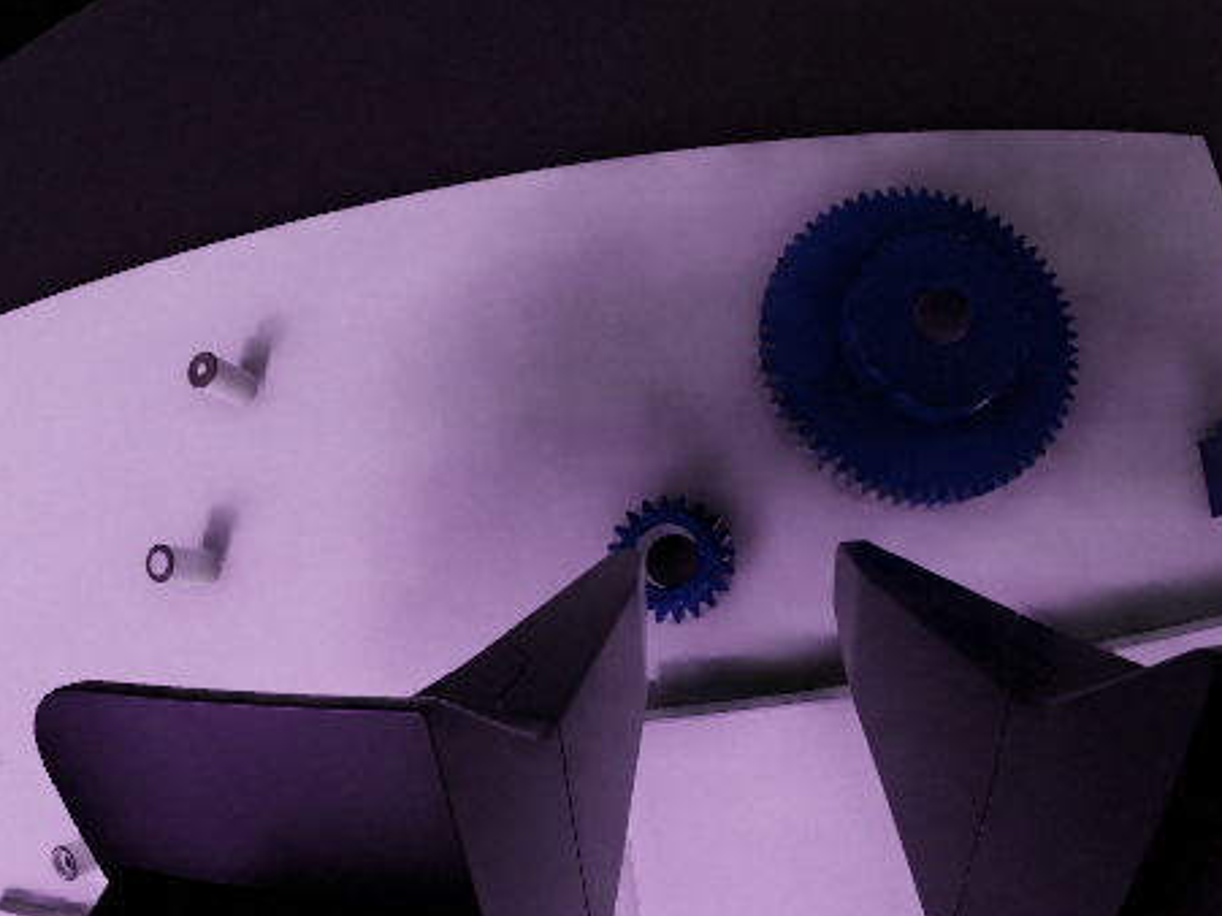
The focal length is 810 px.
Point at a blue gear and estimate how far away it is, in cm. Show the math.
Location: (705, 543)
Opposite edges: (643, 501), (712, 606)
Size in pixels = sqrt((712 - 643)^2 + (606 - 501)^2) = 126 px
Real size: about 2.2 cm
Distance from the camera = focal length * real size / size in pixels = 810 * 2.2 / 126 = 14.1 cm
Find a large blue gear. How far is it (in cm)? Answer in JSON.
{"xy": [898, 405], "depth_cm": 13.7}
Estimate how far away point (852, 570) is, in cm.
10.0
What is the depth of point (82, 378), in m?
0.16
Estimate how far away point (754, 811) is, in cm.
13.0
